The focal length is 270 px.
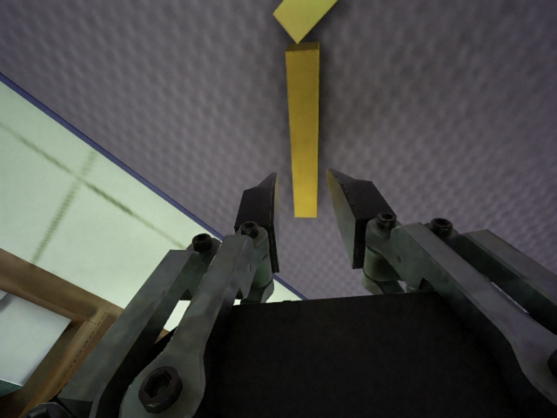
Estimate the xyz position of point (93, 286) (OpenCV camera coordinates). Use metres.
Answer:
(-0.226, 0.095, 0.326)

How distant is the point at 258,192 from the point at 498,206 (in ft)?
0.56

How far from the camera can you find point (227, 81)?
144 millimetres

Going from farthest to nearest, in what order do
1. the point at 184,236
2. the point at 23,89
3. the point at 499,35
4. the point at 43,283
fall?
the point at 43,283, the point at 184,236, the point at 23,89, the point at 499,35

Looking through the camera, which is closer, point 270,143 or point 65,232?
point 270,143

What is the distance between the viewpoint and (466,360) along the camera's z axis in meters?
0.04

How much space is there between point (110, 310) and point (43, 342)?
67mm

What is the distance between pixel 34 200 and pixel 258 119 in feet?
0.73

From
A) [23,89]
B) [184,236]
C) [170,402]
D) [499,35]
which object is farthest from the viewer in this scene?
[184,236]

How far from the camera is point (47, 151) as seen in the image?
7.74 inches

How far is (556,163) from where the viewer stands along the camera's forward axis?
0.15m

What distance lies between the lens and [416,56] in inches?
4.98

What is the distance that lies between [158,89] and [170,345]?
0.494 ft

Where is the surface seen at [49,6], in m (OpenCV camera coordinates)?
(-0.112, -0.099, 0.131)

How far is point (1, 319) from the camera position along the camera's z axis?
0.28 meters

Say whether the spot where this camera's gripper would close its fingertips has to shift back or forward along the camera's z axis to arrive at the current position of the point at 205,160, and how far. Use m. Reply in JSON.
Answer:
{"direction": "forward", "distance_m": 0.040}

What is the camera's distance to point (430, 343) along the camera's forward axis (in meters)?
0.04

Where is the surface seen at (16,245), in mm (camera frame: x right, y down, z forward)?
(-279, 38, 285)

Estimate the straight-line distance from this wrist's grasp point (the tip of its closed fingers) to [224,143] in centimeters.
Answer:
6.0

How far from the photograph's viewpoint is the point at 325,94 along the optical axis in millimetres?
143

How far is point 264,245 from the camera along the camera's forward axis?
7.5 centimetres

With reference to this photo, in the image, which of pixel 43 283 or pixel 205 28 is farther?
pixel 43 283

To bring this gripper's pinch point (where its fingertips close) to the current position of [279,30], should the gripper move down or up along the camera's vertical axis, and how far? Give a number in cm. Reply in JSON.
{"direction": "up", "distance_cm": 6.7}

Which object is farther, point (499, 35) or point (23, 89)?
point (23, 89)

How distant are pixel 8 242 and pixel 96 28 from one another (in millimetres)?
276

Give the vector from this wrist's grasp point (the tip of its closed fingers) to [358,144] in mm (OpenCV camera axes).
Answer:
(35, -21, 20)

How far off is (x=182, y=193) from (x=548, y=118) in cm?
22.4
